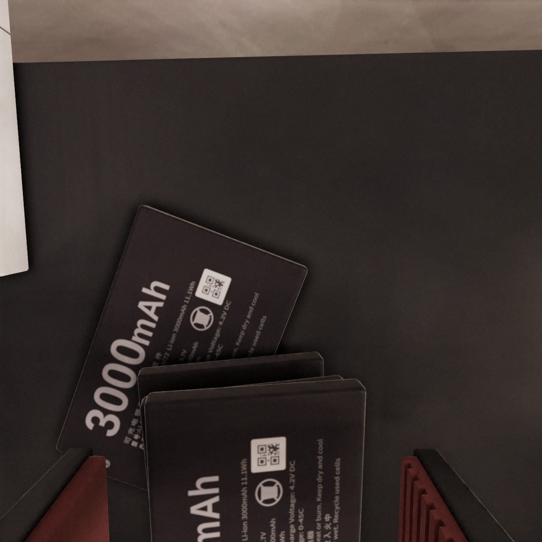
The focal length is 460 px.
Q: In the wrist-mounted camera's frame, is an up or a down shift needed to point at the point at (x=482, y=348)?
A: Up.
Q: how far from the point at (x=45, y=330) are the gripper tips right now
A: Approx. 3.1 in.
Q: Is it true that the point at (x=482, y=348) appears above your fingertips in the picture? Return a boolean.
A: True.
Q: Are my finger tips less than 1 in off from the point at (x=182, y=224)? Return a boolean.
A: False
